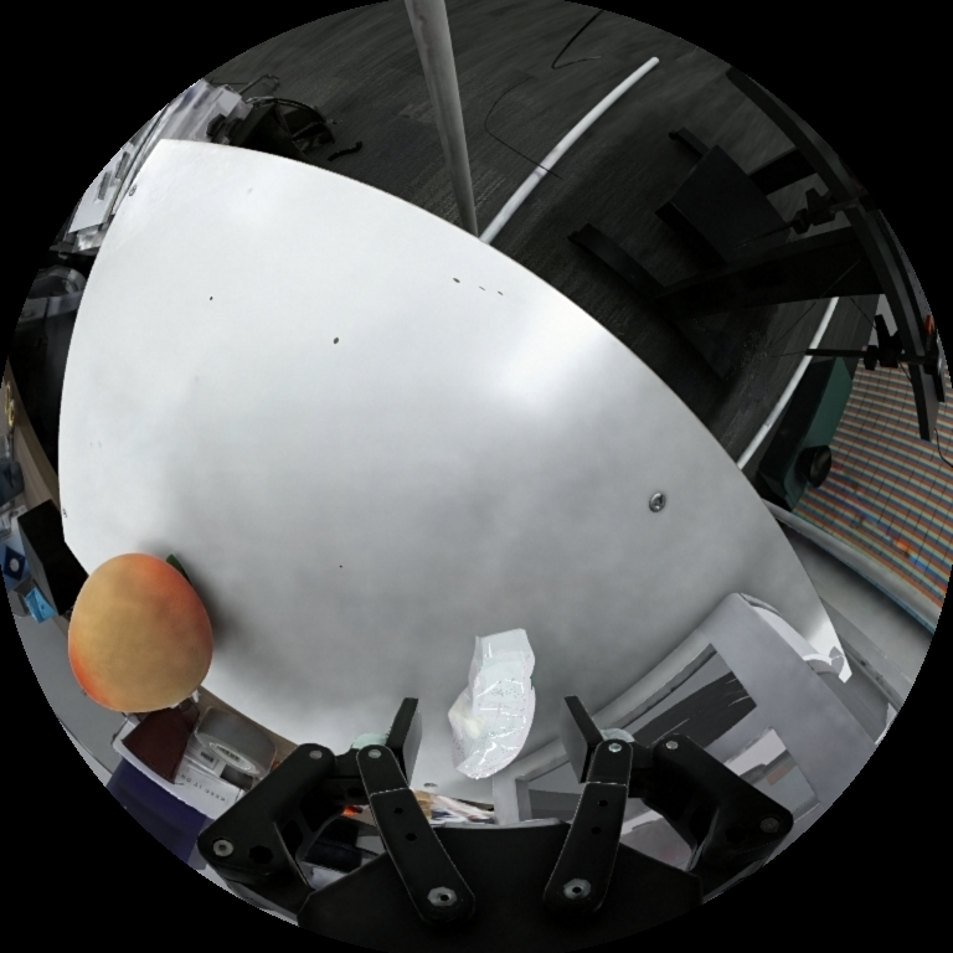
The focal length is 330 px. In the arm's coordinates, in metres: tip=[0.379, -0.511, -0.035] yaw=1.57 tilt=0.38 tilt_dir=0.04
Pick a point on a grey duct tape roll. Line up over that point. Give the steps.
Grey duct tape roll: at (252, 750)
Spot straight below the gripper: (490, 700)
Offset right in the image ≈ -0.279 m
Offset up in the image ≈ -0.254 m
Image right, in the arm's axes = (cos(yaw), sin(yaw)) = (cos(1.57), sin(1.57)) = (0.001, 1.000)
Image up, in the arm's axes = (-sin(yaw), cos(yaw)) = (-1.000, 0.001)
Move = offset right × image right + offset up × image up = -0.279 × (0.001, 1.000) + (-0.254) × (-1.000, 0.001) = (0.254, -0.279) m
Target = tip + move = (0.379, -0.511) + (0.254, -0.279) = (0.633, -0.790) m
Distance to move = √(0.254² + (-0.279)²) = 0.377 m
Already lined up (within 0.02 m)? 0.377 ≥ 0.02, so no
